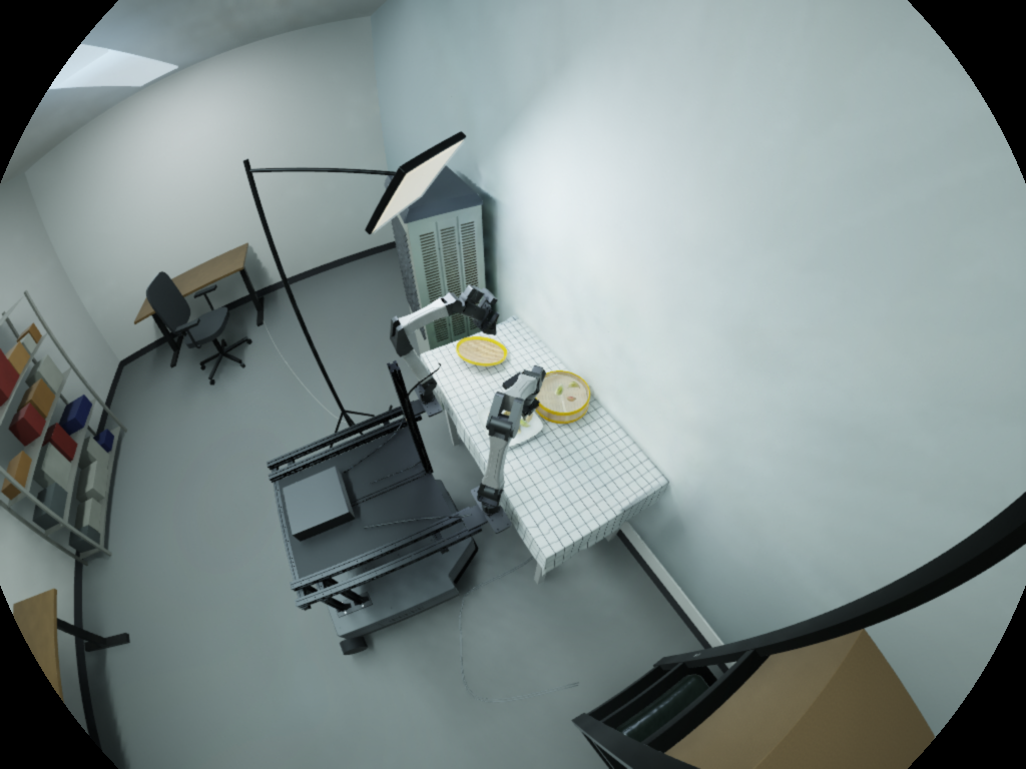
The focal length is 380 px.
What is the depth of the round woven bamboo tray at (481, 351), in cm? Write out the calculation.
Real span ≈ 26.0 cm
Edge pixels: (456, 351), (506, 351)
Apparent span = 506 − 456 = 50 px
Depth = focal length × real span / apparent span = 380 × 26.0 / 50 = 197.6 cm
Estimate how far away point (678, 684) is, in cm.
106.4
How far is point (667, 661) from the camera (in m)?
1.362
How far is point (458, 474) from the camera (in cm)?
230.3
